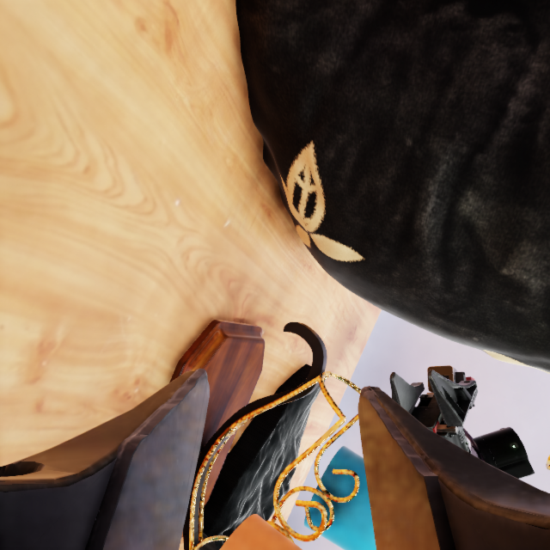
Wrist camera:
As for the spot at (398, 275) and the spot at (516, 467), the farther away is the spot at (516, 467).
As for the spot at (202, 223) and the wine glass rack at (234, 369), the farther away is the wine glass rack at (234, 369).
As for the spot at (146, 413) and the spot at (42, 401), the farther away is the spot at (42, 401).
